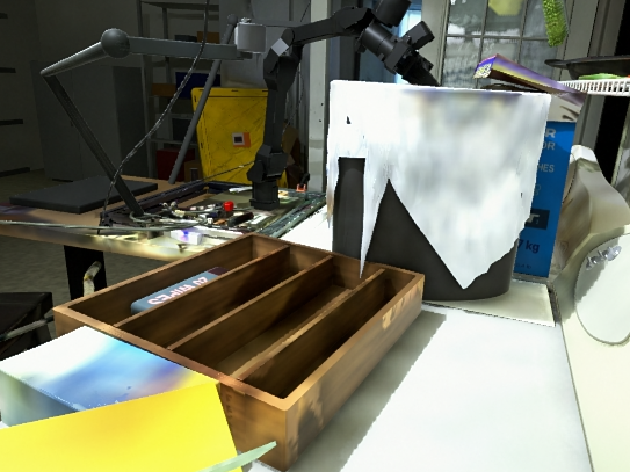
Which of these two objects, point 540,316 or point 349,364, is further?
point 540,316

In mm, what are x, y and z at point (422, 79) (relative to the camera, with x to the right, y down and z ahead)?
(225, -325, 937)

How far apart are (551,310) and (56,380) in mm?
546

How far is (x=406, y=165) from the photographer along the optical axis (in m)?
0.53

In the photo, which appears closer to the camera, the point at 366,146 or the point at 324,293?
the point at 366,146

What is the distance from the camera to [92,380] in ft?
1.17

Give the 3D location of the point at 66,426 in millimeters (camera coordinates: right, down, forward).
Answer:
(-117, 90, 238)

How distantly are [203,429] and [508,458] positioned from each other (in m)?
0.25

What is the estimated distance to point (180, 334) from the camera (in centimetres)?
50.4

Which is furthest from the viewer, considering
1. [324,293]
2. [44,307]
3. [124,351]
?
[44,307]

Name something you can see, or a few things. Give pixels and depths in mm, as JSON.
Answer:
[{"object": "green brush", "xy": [557, 37], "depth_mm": 1135}, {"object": "brown wooden organizer tray", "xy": [310, 319], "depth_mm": 540}, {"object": "trash bin", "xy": [460, 158], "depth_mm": 522}, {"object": "dark grey rectangular slab", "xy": [92, 200], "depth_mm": 1424}]

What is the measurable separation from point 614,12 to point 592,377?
2232mm

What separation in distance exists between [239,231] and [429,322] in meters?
0.68

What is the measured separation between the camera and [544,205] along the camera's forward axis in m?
0.66

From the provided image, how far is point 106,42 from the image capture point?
78.6cm

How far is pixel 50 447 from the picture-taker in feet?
0.74

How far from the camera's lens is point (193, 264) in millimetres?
600

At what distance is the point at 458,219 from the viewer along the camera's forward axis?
21.63 inches
